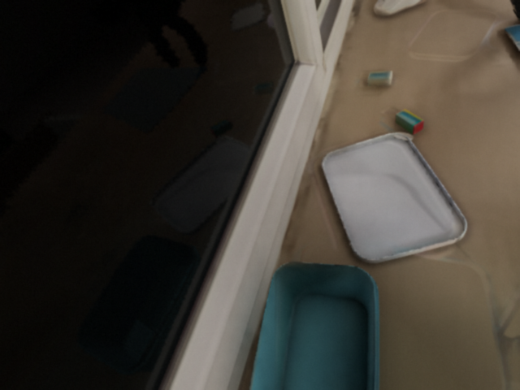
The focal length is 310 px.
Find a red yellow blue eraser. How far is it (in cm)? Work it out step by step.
Pixel: (410, 123)
Endpoints: (396, 113), (422, 129)
Size in the image = sqrt((422 - 396)**2 + (129 - 113)**2) = 31 px
True size ~ 4.1 cm
Distance from the camera = focal length * true size / size in the image = 310 * 4.1 / 31 = 41.0 cm
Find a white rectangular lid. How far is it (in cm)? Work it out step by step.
Pixel: (387, 187)
Endpoints: (338, 216), (439, 180)
Size in the image = sqrt((439 - 338)**2 + (216 - 180)**2) = 107 px
True size ~ 12.4 cm
Distance from the camera = focal length * true size / size in the image = 310 * 12.4 / 107 = 35.9 cm
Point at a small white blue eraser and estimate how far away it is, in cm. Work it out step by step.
Pixel: (371, 80)
Endpoints: (368, 78), (391, 78)
Size in the image = 391 - 368 = 23 px
True size ~ 3.5 cm
Distance from the camera = focal length * true size / size in the image = 310 * 3.5 / 23 = 47.2 cm
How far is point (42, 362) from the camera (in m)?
0.148
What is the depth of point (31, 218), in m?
0.140
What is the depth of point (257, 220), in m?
0.309
